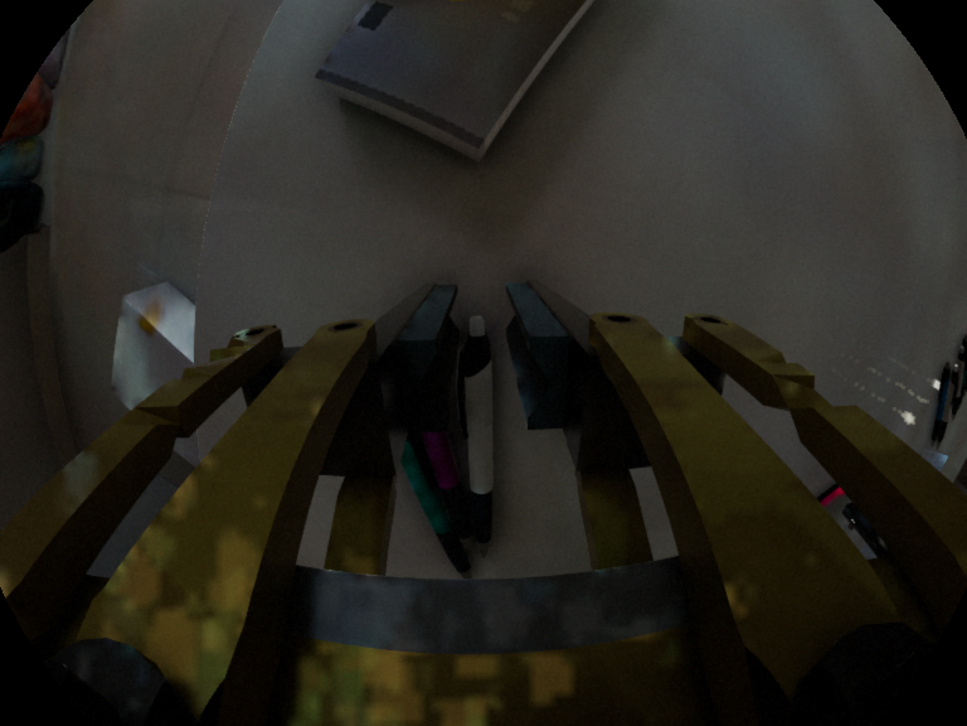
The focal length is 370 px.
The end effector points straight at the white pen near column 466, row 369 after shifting 0 inches left and 1 inch down.
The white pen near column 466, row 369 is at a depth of 6 inches.
